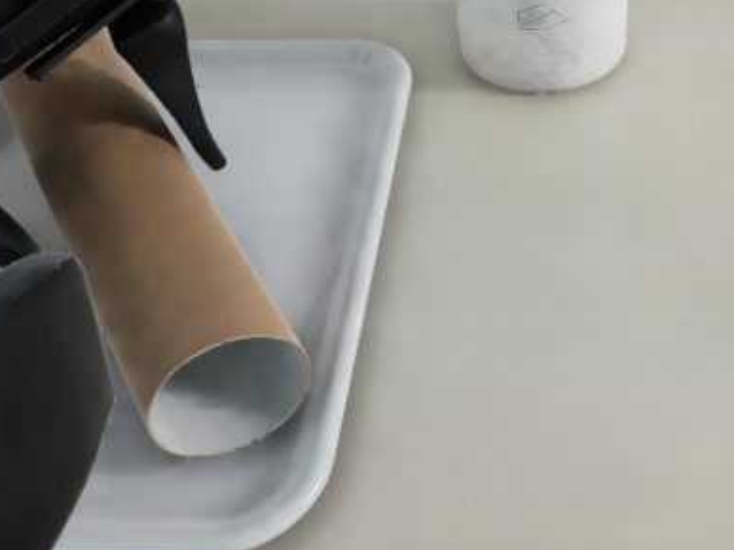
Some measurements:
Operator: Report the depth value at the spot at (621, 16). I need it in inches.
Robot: 17 in from the camera.
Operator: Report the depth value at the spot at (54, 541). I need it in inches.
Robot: 4 in from the camera.
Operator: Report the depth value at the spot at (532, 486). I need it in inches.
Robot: 12 in from the camera.
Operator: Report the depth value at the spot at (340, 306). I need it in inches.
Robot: 14 in from the camera.
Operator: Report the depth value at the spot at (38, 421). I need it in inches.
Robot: 4 in from the camera.
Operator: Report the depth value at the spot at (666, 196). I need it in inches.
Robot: 15 in from the camera.
